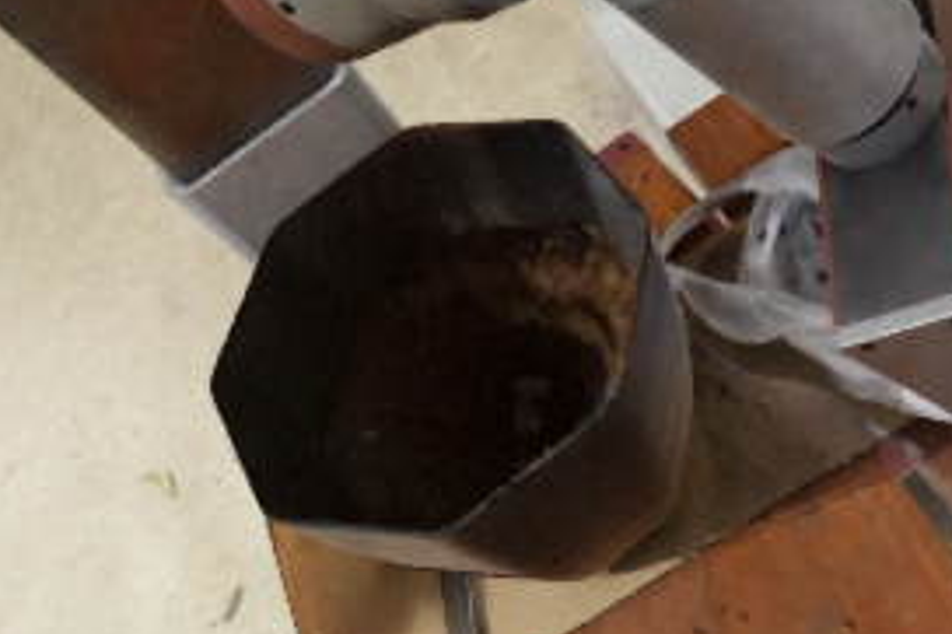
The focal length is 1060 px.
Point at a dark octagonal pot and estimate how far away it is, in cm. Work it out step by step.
Position in the image: (330, 411)
Edges: (221, 350), (689, 350)
Apparent size = 689 − 221 = 468 px
True size ≈ 18.8 cm
Distance from the camera = focal length × true size ÷ apparent size = 1060 × 18.8 ÷ 468 = 42.6 cm
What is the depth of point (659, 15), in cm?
24.8
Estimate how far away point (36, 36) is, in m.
0.567
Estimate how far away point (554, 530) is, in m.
0.389
